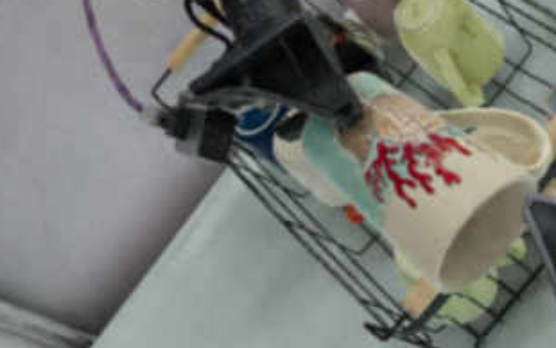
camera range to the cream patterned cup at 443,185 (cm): 58.7
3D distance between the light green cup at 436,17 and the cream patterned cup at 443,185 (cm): 41.3
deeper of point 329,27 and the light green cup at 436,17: light green cup at 436,17
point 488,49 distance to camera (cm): 100.9
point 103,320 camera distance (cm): 132.6
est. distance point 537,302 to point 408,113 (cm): 38.0
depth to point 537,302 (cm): 93.3
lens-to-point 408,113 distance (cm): 62.8
